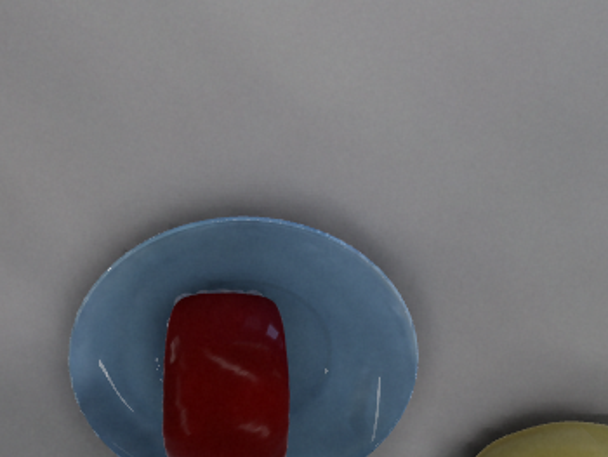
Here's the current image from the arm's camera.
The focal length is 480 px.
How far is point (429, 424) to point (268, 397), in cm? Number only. 7.1
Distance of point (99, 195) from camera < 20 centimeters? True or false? true
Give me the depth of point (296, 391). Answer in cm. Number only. 15.1
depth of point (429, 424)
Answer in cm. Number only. 16.7
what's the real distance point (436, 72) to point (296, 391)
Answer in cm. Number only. 9.8
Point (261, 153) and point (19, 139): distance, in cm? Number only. 6.0
